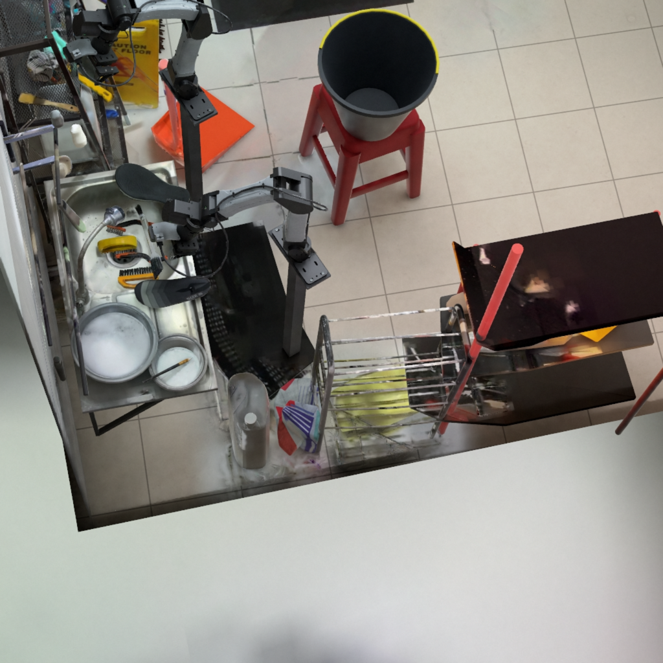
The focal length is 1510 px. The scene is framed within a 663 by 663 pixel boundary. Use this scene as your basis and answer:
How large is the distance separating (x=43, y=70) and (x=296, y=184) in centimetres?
83.7

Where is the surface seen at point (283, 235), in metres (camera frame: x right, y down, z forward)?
(-0.135, -0.268, 4.226)

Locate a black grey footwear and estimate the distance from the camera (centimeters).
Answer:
(153, 296), 427.5 centimeters

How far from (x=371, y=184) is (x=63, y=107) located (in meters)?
1.262

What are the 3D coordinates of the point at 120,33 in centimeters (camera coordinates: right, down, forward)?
(-68.5, -96.9, 492.0)

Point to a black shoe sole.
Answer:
[139, 184]

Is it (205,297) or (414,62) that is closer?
(414,62)

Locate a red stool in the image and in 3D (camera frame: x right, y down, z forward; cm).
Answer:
(318, 120), at (-4.4, -70.9, 507.5)

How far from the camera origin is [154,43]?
4991mm

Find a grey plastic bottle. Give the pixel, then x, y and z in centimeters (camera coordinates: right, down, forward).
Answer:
(246, 396), at (-26.5, 20.3, 471.5)

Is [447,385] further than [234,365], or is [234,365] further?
[234,365]

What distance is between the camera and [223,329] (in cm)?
508.3

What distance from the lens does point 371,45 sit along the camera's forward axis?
474.4 cm

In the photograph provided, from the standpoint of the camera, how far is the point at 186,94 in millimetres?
4482

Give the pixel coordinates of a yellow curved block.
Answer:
[126, 240]

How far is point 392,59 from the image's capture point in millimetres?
4778

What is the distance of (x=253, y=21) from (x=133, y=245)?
144.1cm

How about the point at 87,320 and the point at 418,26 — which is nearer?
the point at 87,320

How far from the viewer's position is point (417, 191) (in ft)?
17.313

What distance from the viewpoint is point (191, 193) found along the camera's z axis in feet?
16.713

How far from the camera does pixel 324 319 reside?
169.34 inches

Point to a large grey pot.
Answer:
(114, 327)

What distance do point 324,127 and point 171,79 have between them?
916 mm
